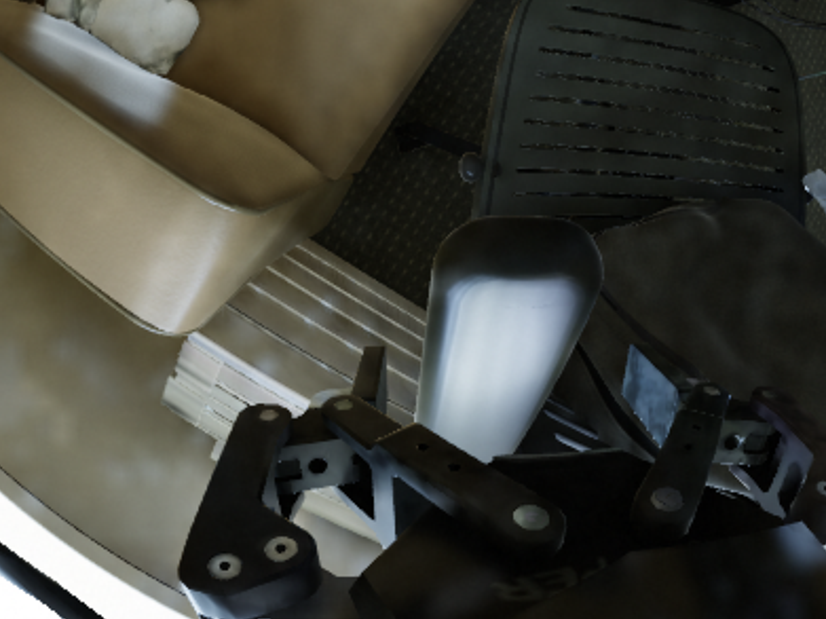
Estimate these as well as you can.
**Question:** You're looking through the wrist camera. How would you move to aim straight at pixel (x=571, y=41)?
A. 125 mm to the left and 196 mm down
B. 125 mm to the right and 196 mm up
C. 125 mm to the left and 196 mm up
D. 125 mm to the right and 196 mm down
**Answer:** B

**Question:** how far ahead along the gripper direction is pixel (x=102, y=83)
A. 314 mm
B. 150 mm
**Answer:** B

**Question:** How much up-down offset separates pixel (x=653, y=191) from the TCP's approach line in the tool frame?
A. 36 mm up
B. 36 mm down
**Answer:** A

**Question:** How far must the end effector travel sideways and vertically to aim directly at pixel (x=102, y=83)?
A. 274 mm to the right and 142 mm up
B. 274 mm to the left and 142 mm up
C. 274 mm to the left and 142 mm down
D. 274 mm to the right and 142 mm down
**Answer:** B

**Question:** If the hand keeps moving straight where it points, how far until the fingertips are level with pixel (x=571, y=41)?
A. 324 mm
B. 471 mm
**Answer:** A

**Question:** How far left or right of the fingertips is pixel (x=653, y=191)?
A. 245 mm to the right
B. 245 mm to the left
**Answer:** A

